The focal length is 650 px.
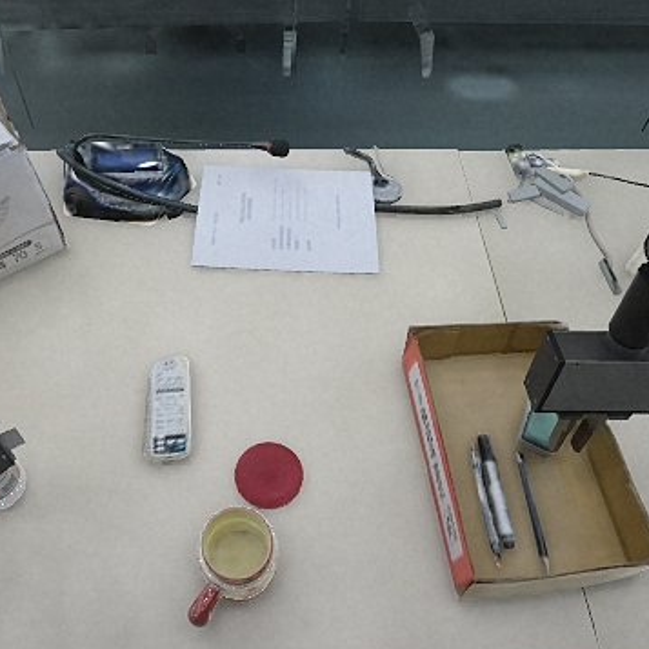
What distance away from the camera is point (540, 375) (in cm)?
69.4

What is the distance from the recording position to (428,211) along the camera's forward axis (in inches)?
43.79

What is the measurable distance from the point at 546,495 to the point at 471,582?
0.189m

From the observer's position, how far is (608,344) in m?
0.666

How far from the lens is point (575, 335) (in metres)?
0.680

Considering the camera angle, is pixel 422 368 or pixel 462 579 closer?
pixel 462 579

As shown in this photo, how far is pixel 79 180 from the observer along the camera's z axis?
105.4 cm

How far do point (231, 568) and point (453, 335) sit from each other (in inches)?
17.02

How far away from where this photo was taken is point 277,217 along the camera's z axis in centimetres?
106.8

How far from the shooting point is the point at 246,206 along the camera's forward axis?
42.21 inches

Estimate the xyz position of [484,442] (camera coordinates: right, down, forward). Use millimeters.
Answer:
(210, 157, 880)

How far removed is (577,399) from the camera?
696mm

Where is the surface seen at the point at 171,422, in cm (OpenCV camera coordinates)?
(-20.5, 13.0, 84.7)

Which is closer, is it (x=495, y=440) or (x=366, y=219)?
(x=495, y=440)

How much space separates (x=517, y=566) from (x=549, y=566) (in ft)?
0.133

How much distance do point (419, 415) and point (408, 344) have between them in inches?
3.97
